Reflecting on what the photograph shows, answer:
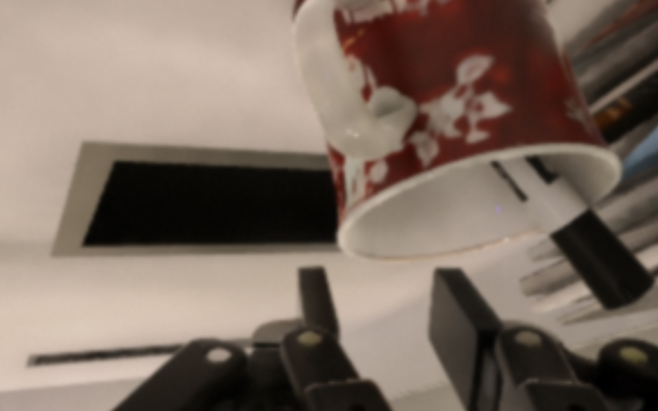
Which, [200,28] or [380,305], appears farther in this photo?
[380,305]

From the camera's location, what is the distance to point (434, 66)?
0.190 m

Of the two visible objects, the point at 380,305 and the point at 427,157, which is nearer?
the point at 427,157

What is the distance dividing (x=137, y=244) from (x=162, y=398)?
0.351 metres

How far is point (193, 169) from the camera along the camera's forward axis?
48.5 cm

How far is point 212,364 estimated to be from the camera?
0.378 feet

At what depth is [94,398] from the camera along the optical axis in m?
0.922

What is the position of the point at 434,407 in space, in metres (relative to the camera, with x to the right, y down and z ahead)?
(0.132, 0.259, 0.819)

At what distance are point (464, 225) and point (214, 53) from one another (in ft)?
0.403

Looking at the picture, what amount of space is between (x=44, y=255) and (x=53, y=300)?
0.116 meters

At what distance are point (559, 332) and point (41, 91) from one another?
52.6 centimetres

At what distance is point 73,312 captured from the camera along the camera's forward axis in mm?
562

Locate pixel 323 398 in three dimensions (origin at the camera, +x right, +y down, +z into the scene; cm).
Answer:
(-0.1, 3.1, 10.0)

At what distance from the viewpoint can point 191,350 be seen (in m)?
0.119

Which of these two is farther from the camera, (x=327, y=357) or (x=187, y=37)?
(x=187, y=37)

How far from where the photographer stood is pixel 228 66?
0.874 ft

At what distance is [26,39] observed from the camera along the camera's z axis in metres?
0.224

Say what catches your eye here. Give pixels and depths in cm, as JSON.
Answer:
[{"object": "red mug", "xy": [400, 19], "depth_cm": 19.9}, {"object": "grey magazine", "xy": [613, 66], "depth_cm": 28.6}, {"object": "marker", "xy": [543, 205], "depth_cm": 22.4}]
